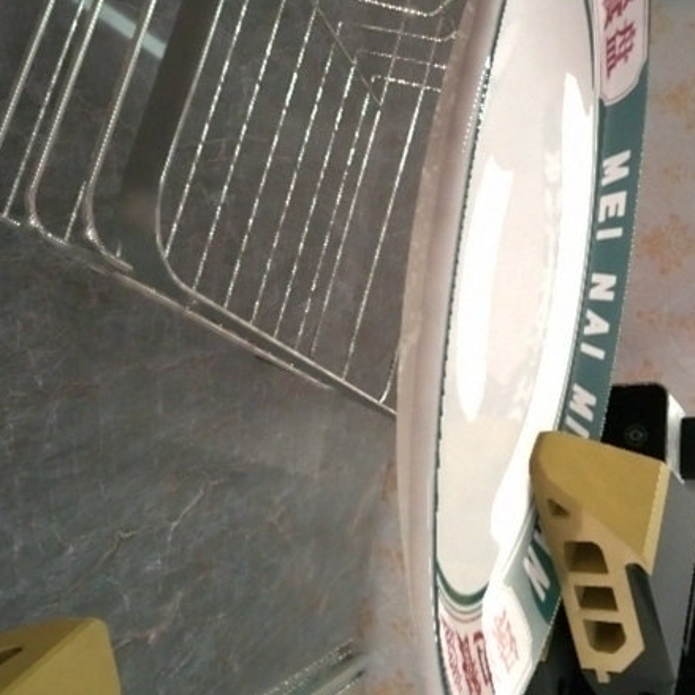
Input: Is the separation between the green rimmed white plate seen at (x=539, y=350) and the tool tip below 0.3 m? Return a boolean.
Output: True
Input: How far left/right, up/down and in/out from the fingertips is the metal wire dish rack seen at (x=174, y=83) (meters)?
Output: 0.074 to the left; 0.035 up; 0.191 forward
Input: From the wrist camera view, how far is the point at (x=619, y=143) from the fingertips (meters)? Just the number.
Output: 0.177
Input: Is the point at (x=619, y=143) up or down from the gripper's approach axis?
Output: up
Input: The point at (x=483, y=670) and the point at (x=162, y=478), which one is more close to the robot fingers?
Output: point at (x=483, y=670)
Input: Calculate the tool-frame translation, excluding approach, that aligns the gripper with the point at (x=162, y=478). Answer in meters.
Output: 0.145 to the left; 0.196 down
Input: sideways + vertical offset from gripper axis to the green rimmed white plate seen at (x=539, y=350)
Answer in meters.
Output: 0.031 to the right; 0.021 down
